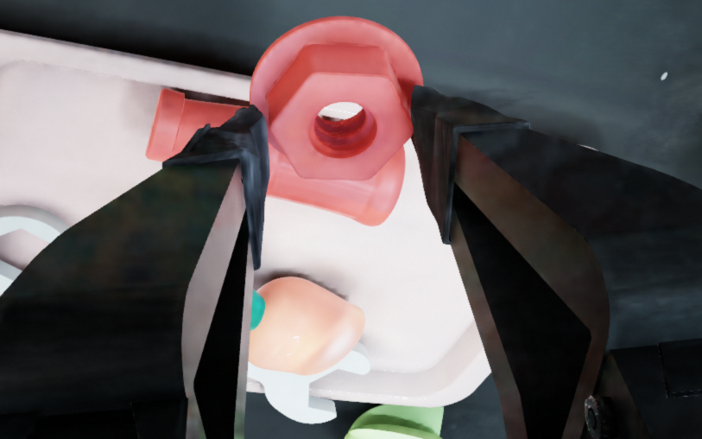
Give me the depth of the red nut at [354, 73].
approximately 136 millimeters
Give me the depth of the surface at [21, 251].
approximately 268 millimeters
Give me the depth of the grey wrench at [30, 216].
approximately 248 millimeters
Give me the depth of the surface at [395, 47].
approximately 144 millimeters
Give me the depth of the surface at [320, 25].
approximately 139 millimeters
Give me the depth of the surface at [405, 380].
approximately 337 millimeters
Is the surface at [50, 245] nearer to the point the photo was taken from than the surface at [362, 270]? Return a boolean.
true
